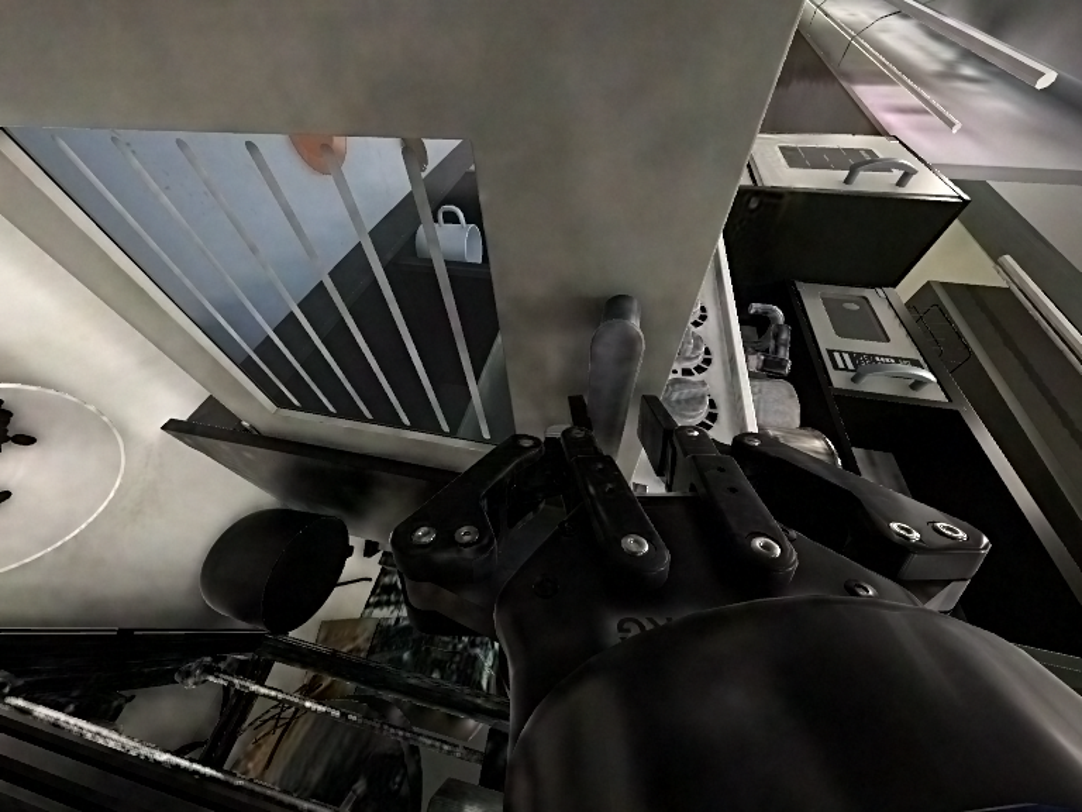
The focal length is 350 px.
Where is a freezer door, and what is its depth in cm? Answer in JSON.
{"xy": [846, 167], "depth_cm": 62.5}
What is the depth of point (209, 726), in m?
0.414
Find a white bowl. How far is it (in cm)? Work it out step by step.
Pixel: (76, 460)
Opposite edges: (62, 391), (62, 542)
Size in the image = 542 − 391 = 151 px
Actual size ≈ 10.2 cm
Depth = focal length × actual size / size in the image = 350 × 10.2 / 151 = 23.6 cm
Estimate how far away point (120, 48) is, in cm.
10.8
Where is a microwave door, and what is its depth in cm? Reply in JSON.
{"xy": [848, 320], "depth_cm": 61.9}
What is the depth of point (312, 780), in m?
0.434
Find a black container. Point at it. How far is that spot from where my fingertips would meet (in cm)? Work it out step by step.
Where the fingertips would meet: at (610, 414), depth ≈ 17.1 cm
Black container: at (292, 585), depth ≈ 45.8 cm
Forward = object depth − fingertip depth = 45.8 − 17.1 = 28.7 cm
Right of the fingertips ≈ -35.5 cm
Down from the fingertips ≈ 22.9 cm
Distance = √(forward² + right² + down²) = √(28.7² + (-35.5)² + 22.9²) = 51.1 cm
